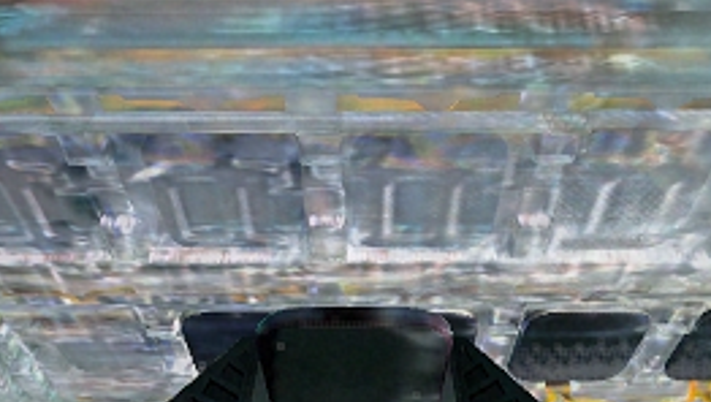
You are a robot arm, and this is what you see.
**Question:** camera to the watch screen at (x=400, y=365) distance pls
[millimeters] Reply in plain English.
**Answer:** The watch screen at (x=400, y=365) has a depth from the camera of 131 millimeters.

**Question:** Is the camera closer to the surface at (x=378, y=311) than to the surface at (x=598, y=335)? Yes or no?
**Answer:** yes

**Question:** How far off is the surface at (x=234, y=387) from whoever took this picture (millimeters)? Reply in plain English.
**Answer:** The distance between the camera and the surface at (x=234, y=387) comes out to 125 millimeters.

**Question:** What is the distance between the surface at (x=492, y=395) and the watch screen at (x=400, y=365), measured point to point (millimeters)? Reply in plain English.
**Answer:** Taking depth into account, the surface at (x=492, y=395) and the watch screen at (x=400, y=365) are 18 millimeters apart.

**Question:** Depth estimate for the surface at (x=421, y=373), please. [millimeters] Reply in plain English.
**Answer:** Relative to the camera, the surface at (x=421, y=373) sits at a depth of 134 millimeters.

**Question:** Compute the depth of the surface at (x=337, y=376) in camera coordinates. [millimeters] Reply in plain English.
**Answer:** In this image, the depth of the surface at (x=337, y=376) is roughly 135 millimeters.

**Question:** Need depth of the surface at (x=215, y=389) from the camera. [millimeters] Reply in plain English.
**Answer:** Measured from the camera, the surface at (x=215, y=389) is 127 millimeters away.

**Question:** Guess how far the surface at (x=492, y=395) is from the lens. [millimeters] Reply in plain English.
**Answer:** The distance from the camera to the surface at (x=492, y=395) is 125 millimeters.

